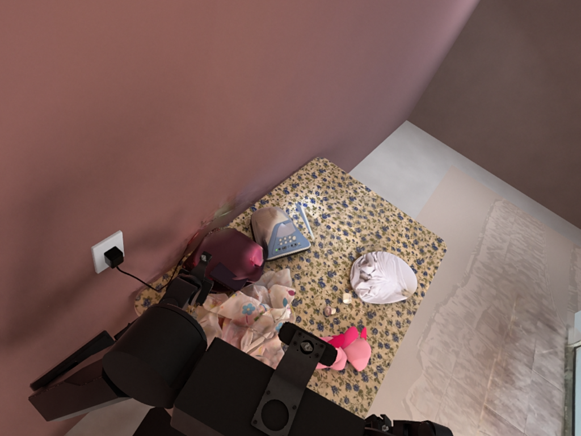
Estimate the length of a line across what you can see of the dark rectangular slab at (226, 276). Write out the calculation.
Actual size ≈ 11.2 cm
Edge pixels: (214, 268), (243, 286)
Size in pixels = √((243 - 214)² + (286 - 268)²) = 34 px
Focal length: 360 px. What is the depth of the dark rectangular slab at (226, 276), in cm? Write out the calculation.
Depth = focal length × actual size / size in pixels = 360 × 11.2 / 34 = 118.6 cm
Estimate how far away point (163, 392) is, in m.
0.527
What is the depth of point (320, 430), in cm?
51.5
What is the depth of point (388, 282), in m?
1.468
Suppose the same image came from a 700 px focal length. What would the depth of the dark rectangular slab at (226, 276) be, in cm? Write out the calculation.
Depth = focal length × actual size / size in pixels = 700 × 11.2 / 34 = 230.6 cm
